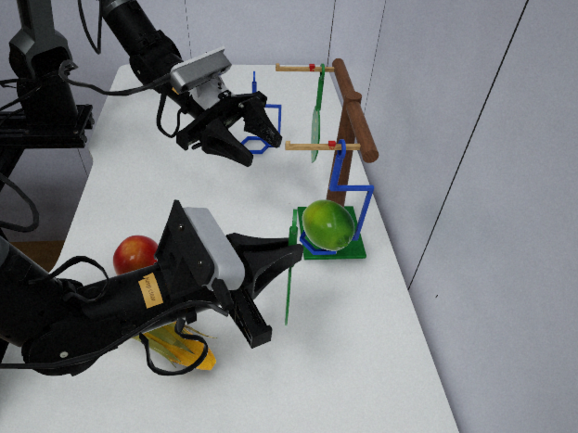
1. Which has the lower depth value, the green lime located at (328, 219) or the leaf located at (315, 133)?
The green lime
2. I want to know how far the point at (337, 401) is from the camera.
0.570 metres
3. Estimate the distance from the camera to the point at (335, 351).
0.621 metres
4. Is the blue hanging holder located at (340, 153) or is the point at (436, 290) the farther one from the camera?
The point at (436, 290)
